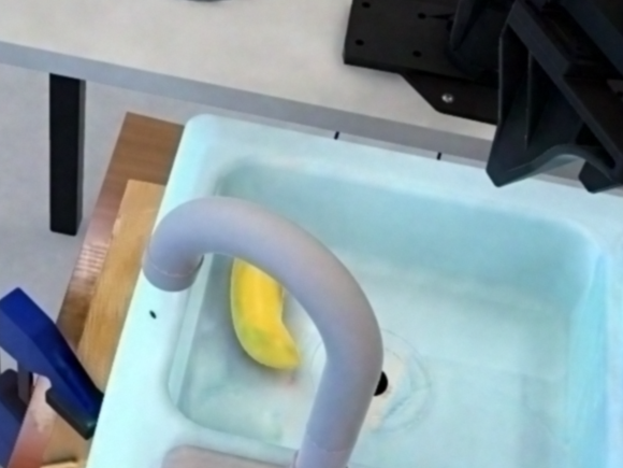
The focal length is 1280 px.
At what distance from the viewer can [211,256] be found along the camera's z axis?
671mm

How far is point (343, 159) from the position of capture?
0.669 meters

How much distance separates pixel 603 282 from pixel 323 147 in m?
0.155

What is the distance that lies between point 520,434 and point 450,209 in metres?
0.118

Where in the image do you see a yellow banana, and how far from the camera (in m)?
(264, 326), 0.634 m

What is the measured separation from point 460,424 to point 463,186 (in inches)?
4.78

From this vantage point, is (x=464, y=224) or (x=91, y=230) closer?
(x=464, y=224)

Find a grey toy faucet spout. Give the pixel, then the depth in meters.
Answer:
[349, 363], 0.409 meters

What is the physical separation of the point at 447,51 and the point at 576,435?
33.6 centimetres

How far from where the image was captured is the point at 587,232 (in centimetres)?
66.5

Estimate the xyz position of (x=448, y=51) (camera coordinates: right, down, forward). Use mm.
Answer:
(93, -125, 881)

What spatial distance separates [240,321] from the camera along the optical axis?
2.102 ft

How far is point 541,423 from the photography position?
0.656 m

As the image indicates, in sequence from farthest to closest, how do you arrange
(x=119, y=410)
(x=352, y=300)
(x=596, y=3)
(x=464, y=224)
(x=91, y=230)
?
(x=91, y=230) → (x=464, y=224) → (x=119, y=410) → (x=596, y=3) → (x=352, y=300)

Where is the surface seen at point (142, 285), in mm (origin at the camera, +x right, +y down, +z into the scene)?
(-80, 24, 599)

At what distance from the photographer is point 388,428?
0.641 metres

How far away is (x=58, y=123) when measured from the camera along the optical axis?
4.835ft

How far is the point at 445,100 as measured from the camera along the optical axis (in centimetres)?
86.6

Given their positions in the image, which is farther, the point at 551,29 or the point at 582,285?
the point at 582,285
